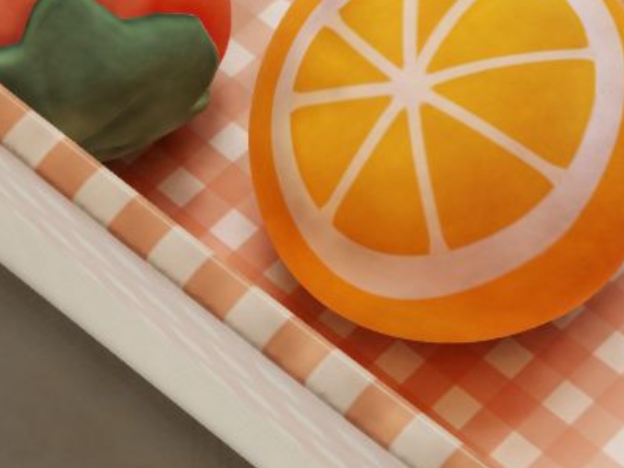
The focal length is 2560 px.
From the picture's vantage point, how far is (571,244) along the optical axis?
316 millimetres

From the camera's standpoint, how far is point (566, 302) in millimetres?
322

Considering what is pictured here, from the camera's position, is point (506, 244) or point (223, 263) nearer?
point (223, 263)

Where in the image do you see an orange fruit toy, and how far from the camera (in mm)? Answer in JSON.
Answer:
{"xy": [401, 178], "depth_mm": 316}

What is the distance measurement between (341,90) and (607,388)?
0.178ft

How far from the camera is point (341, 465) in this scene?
0.27 m

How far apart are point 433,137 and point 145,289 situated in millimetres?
62

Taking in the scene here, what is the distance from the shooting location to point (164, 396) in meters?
0.35

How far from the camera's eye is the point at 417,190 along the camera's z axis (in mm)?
316

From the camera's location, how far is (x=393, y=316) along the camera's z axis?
325 millimetres

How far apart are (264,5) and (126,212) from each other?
0.447 ft

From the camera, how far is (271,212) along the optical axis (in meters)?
0.33

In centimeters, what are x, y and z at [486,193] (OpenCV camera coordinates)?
(2.1, -0.5, 31.3)

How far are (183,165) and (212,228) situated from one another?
0.01m

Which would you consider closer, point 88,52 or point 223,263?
point 223,263

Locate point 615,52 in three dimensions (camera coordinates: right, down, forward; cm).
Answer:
(3.8, -2.3, 31.9)

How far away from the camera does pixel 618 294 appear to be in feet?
1.13

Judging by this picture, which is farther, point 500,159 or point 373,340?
point 373,340
